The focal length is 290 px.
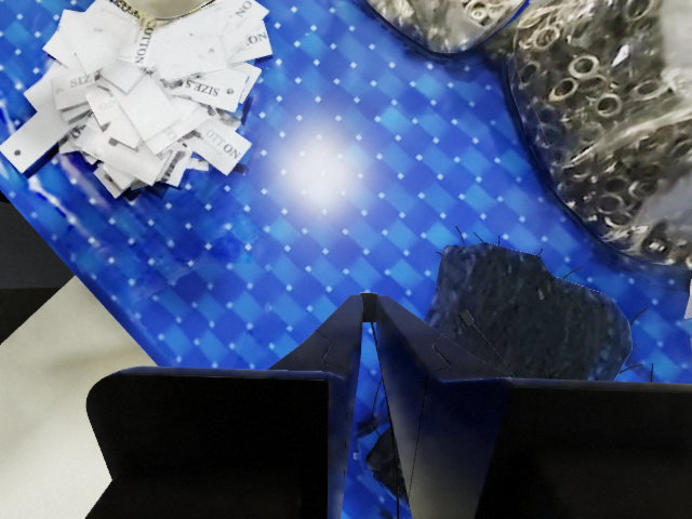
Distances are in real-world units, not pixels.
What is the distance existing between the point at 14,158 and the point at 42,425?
231 mm

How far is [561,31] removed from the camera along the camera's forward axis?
201 millimetres

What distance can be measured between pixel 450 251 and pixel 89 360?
331 millimetres

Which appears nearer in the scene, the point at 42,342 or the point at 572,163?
the point at 572,163

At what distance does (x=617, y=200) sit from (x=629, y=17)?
0.117 meters

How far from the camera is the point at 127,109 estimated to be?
0.756ft

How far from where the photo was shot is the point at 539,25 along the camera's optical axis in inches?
8.20

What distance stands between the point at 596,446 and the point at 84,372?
0.355 meters

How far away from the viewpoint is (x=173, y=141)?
0.228 metres

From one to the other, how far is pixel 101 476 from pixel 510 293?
14.90 inches

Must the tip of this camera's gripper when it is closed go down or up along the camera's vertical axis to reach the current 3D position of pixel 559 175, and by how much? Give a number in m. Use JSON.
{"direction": "up", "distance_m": 0.083}

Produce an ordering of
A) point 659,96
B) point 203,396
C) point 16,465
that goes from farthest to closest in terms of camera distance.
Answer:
point 16,465 > point 659,96 > point 203,396

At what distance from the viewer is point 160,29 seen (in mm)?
236

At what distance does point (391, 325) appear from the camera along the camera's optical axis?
80 mm

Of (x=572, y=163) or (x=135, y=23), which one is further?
(x=135, y=23)

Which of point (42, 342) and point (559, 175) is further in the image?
point (42, 342)

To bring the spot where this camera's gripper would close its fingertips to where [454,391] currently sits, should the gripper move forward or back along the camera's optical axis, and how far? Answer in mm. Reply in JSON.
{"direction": "back", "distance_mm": 63}

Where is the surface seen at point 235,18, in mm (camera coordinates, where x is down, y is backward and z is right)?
(-205, -248, -95)

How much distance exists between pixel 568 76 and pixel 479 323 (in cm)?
18.6

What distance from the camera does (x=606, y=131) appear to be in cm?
19.9

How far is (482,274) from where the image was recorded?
22.7 cm

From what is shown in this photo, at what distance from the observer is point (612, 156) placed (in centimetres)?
20.3

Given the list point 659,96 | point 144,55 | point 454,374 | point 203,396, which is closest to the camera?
point 203,396

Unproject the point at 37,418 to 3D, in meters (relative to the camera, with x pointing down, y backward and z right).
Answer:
(0.141, -0.257, -0.273)

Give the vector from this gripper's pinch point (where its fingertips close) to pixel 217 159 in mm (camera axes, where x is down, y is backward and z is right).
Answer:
(-100, -129, -112)

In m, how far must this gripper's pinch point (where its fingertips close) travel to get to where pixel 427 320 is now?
0.140

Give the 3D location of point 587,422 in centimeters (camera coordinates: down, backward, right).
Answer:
(1.9, -3.4, 2.8)
